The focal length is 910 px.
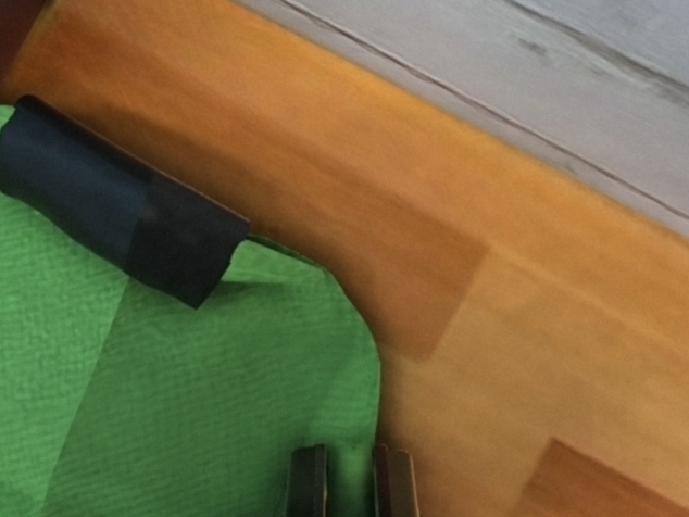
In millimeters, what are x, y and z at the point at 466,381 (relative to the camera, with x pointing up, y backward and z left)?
(-26, -192, -26)

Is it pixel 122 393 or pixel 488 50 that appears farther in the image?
pixel 122 393

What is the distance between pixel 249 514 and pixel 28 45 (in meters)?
0.106

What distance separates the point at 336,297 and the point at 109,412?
0.160 ft

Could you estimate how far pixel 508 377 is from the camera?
0.631 feet

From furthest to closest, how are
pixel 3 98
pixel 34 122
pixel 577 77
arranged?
1. pixel 3 98
2. pixel 34 122
3. pixel 577 77

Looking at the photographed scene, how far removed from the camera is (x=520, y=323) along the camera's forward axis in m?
0.192

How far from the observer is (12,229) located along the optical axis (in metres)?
0.182

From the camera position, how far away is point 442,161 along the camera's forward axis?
0.630ft

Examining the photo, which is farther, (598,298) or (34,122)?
(598,298)

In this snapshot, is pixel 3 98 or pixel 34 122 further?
pixel 3 98

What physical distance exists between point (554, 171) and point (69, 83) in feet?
0.337

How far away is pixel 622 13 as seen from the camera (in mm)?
115

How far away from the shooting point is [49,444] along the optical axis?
0.169 m

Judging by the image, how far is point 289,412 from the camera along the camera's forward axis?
0.184 m

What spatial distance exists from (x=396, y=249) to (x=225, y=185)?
0.038 meters

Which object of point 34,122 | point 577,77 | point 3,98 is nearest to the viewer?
point 577,77

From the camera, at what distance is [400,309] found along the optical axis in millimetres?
192

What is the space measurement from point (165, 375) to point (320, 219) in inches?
1.79

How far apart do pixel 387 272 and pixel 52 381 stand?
0.230ft

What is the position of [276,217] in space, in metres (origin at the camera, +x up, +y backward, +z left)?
(0.008, -0.191, 0.014)

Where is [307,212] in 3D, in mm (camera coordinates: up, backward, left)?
(10, -191, 8)

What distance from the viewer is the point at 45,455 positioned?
16.9 centimetres
